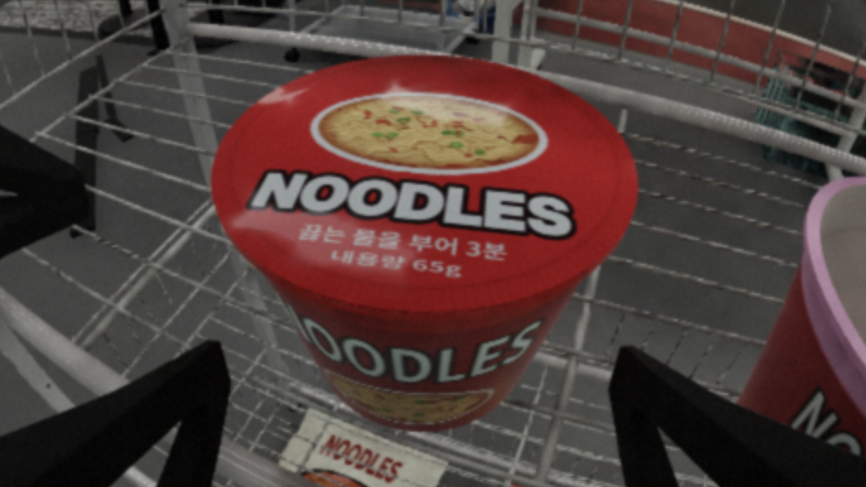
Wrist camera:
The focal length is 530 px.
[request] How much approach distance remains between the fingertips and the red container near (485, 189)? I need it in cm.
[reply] 0.6 cm.
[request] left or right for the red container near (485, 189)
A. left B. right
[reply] B. right
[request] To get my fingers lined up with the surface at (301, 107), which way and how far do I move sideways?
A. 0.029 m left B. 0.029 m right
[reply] A. 0.029 m left
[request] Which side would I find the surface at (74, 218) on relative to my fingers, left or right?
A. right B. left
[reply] B. left
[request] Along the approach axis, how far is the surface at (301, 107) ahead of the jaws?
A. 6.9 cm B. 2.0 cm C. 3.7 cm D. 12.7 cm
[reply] C. 3.7 cm
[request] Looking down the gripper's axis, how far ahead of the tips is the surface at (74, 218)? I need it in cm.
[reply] 1.8 cm.
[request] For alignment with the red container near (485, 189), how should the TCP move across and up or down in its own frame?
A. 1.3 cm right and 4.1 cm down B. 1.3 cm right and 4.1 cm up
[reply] B. 1.3 cm right and 4.1 cm up
